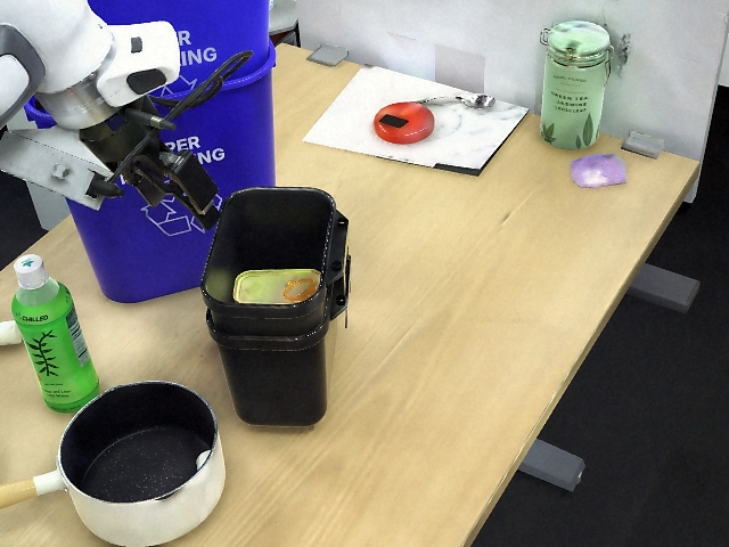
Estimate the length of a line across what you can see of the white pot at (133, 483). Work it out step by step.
Actual size ≈ 17.1 cm
Edges: (96, 535), (144, 381)
Size in the image = sqrt((144 - 96)^2 + (535 - 381)^2) = 161 px
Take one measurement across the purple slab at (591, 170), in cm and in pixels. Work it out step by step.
Actual size ≈ 7.6 cm
Edges: (571, 172), (625, 168)
Size in the image = sqrt((625 - 571)^2 + (172 - 168)^2) = 54 px
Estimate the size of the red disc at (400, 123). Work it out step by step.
Actual size ≈ 9.2 cm
Edges: (373, 123), (434, 123)
Size in the image = 434 - 373 = 61 px
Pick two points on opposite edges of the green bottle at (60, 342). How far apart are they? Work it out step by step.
Actual size ≈ 6.1 cm
Edges: (28, 353), (83, 335)
Size in the image = sqrt((83 - 28)^2 + (353 - 335)^2) = 58 px
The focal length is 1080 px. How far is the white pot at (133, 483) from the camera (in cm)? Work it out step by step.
Distance from the camera = focal length * actual size / size in the image = 1080 * 17.1 / 161 = 114.7 cm
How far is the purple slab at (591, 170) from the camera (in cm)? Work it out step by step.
Distance from the camera = focal length * actual size / size in the image = 1080 * 7.6 / 54 = 152.0 cm
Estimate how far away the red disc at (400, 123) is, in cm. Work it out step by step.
Distance from the camera = focal length * actual size / size in the image = 1080 * 9.2 / 61 = 162.9 cm
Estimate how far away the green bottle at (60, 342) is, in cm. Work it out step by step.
Distance from the camera = focal length * actual size / size in the image = 1080 * 6.1 / 58 = 113.6 cm
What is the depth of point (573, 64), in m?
1.489
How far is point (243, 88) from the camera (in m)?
1.210
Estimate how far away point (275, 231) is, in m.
1.241
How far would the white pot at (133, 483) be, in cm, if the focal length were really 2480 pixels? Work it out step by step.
Distance from the camera = focal length * actual size / size in the image = 2480 * 17.1 / 161 = 263.4 cm
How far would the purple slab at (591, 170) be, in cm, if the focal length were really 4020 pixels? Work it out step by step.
Distance from the camera = focal length * actual size / size in the image = 4020 * 7.6 / 54 = 565.8 cm
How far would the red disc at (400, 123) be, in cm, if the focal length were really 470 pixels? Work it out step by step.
Distance from the camera = focal length * actual size / size in the image = 470 * 9.2 / 61 = 70.9 cm
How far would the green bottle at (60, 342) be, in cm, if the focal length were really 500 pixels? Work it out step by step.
Distance from the camera = focal length * actual size / size in the image = 500 * 6.1 / 58 = 52.6 cm
